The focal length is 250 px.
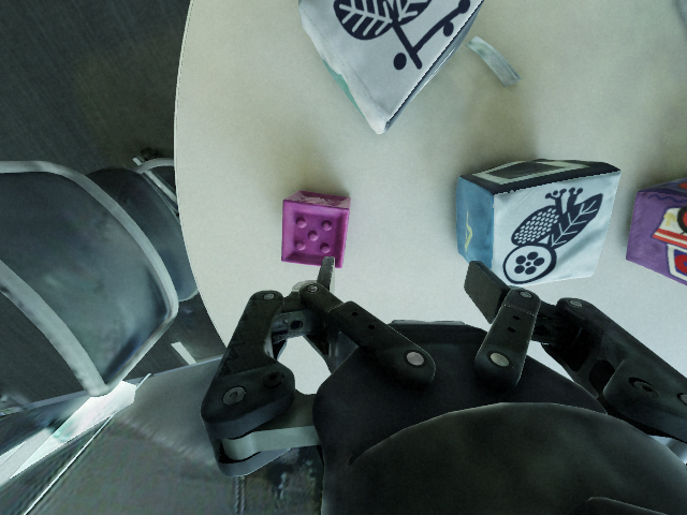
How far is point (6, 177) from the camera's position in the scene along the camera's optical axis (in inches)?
18.80

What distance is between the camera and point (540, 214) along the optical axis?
167mm

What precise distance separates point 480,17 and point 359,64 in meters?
0.131

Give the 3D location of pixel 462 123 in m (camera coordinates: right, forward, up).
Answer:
(0.105, 0.217, 0.117)

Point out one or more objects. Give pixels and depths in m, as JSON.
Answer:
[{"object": "chair", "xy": [90, 252], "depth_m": 0.525}, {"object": "picture block", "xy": [507, 203], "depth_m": 0.164}, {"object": "pink block", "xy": [310, 215], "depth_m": 0.209}]

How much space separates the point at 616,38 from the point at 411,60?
0.625 feet

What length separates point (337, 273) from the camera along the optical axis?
0.287m

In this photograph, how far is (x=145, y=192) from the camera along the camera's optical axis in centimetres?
76.1

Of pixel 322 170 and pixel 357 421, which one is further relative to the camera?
pixel 322 170

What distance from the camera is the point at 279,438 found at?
7.1 centimetres

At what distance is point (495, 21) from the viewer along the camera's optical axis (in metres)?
0.188

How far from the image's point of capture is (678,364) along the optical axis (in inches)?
12.32

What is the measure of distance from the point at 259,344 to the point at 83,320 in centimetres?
58.4

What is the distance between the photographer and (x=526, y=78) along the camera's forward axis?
0.658ft

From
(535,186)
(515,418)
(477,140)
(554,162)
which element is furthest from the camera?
(477,140)

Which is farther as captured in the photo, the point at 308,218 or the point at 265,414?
the point at 308,218

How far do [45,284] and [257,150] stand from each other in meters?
0.469

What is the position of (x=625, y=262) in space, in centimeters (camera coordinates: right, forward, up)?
(30.6, 26.0, -0.5)
